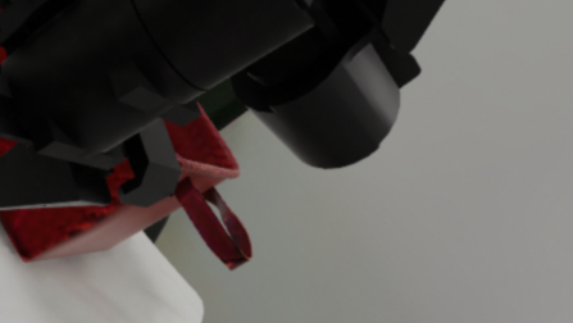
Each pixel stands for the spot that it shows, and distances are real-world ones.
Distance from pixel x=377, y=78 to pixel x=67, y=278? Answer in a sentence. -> The segment joining pixel x=67, y=278 and pixel x=377, y=78 has a length of 41.4 cm.
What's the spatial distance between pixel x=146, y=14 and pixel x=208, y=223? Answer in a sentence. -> The real-world distance between pixel x=146, y=14 and pixel x=208, y=223 is approximately 37.7 cm.
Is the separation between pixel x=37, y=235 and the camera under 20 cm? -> No.
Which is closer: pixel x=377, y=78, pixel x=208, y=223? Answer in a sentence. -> In the comparison between pixel x=377, y=78 and pixel x=208, y=223, the closer to the camera is pixel x=377, y=78.
